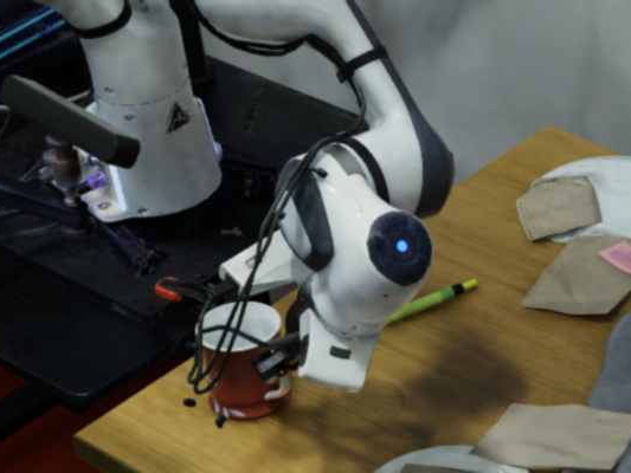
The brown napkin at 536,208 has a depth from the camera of 11 feet.
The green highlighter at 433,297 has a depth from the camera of 11 feet.
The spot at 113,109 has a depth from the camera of 11 feet.
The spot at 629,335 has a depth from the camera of 10 feet.
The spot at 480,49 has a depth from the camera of 12 feet.
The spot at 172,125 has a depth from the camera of 11 feet.
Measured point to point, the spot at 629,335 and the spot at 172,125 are 2 feet apart.
